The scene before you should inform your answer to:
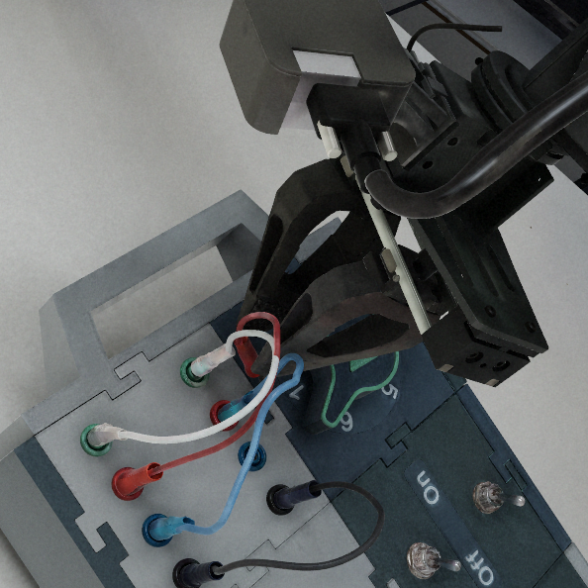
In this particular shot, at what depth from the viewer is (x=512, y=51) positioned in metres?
0.88

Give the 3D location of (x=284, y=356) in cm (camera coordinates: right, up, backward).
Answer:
(-0.4, -2.6, -41.2)

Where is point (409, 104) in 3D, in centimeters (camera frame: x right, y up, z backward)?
(3.7, 6.2, -32.9)

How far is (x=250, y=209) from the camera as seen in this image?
19.68 inches

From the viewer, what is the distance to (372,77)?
300 mm

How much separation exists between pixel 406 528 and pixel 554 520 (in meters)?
0.10

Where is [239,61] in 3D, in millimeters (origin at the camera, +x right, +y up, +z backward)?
(-17, 72, -312)

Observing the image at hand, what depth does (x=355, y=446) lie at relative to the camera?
48.3 cm

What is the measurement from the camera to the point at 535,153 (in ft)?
1.13

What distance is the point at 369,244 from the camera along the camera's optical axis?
0.43 meters

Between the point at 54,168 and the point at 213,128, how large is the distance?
0.11 metres

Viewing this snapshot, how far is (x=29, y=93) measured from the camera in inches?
22.11

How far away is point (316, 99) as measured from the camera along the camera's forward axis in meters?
0.29

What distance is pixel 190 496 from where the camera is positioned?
17.04 inches
